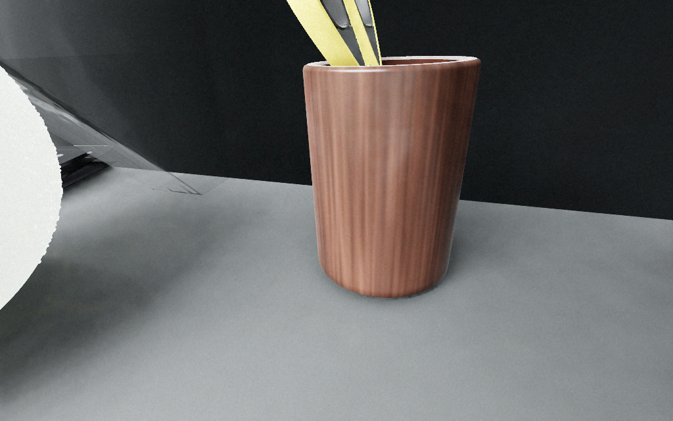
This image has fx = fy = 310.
**please estimate depth for the point at (476, 202)
[A] 0.246 meters
[B] 0.114 meters
[C] 0.053 meters**
A

**The cup seen at (380, 127): more than 0.3 meters from the lens or not?
[A] Yes
[B] No**
B

**How much distance separates the camera from the point at (489, 246)?
[A] 0.194 meters
[B] 0.401 meters
[C] 0.135 meters
[D] 0.279 meters**
A

